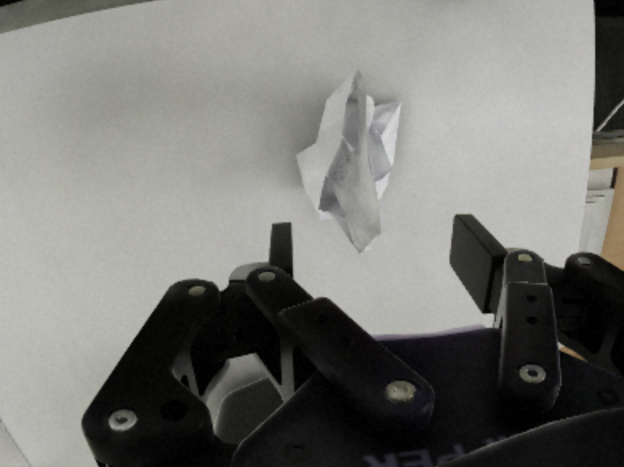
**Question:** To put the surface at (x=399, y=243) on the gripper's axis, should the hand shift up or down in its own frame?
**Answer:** down

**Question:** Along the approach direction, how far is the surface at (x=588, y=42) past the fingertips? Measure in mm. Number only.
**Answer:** 144

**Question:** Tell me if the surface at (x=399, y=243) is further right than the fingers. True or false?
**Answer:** true

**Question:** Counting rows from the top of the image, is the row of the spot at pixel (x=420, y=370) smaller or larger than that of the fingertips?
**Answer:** larger

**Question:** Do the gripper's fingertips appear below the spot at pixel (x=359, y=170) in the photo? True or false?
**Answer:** true

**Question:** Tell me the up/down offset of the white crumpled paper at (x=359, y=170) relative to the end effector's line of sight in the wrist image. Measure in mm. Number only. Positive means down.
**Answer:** -2

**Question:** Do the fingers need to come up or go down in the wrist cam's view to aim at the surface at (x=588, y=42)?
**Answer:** up

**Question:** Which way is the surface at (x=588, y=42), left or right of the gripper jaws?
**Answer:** right

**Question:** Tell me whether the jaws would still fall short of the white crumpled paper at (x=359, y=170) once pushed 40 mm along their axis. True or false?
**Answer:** true

